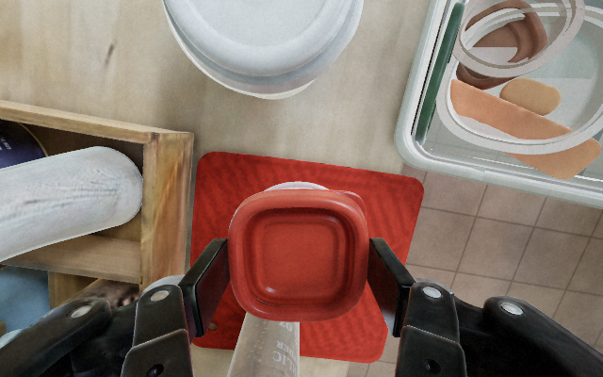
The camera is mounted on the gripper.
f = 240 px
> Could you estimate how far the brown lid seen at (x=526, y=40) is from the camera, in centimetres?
21
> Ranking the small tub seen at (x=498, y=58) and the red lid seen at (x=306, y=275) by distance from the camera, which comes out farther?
small tub
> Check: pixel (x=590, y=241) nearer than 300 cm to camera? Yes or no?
yes
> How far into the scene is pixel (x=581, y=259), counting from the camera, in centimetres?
122
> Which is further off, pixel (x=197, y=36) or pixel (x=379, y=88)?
pixel (x=379, y=88)
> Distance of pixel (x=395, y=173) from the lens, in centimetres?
20
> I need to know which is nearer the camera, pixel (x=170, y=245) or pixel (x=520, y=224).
pixel (x=170, y=245)
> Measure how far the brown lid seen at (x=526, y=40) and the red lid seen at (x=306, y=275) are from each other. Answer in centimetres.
27
